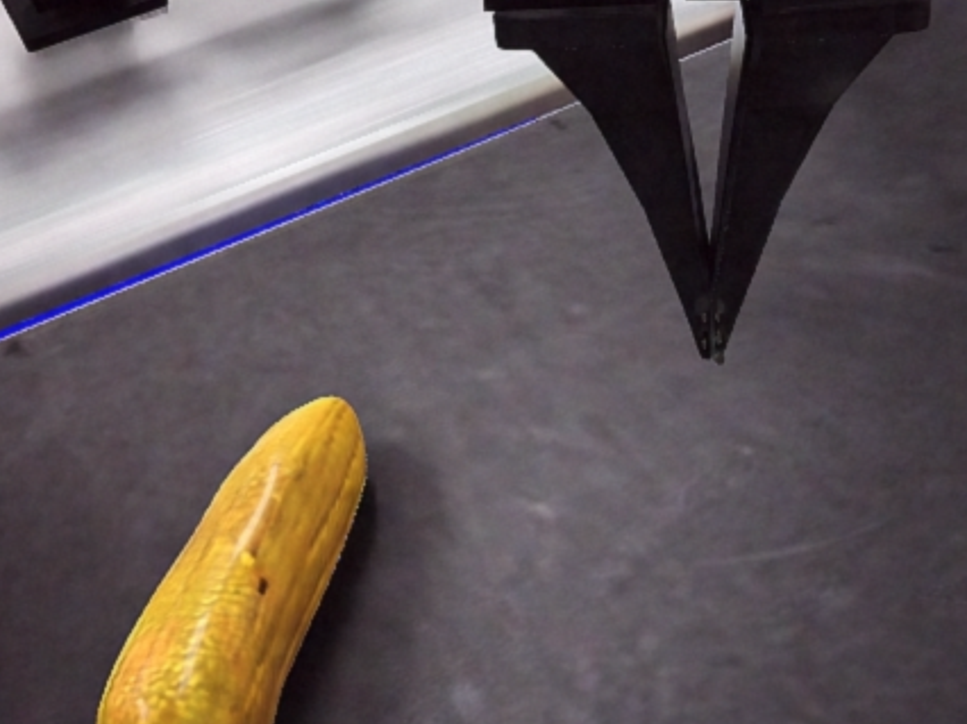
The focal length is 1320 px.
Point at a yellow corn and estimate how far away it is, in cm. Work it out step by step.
Position in the image: (278, 566)
Edge pixels: (170, 571), (310, 626)
Apparent size = sqrt((310 - 170)^2 + (626 - 571)^2) = 150 px
True size: about 3.9 cm
Depth = focal length * true size / apparent size = 1320 * 3.9 / 150 = 34.3 cm
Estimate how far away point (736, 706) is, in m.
0.34
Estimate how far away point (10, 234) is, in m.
0.50
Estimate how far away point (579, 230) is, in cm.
47.2
